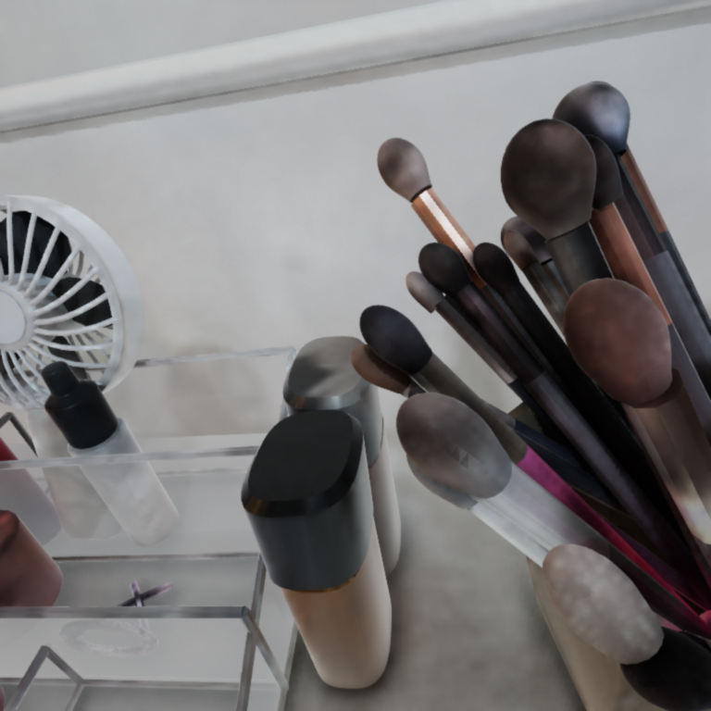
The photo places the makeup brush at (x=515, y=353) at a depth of 4.4 inches.
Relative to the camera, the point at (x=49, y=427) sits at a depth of 6.9 inches.
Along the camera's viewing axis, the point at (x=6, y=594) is 6.2 inches out.
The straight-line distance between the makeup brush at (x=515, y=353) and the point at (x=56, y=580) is 7.3 inches.
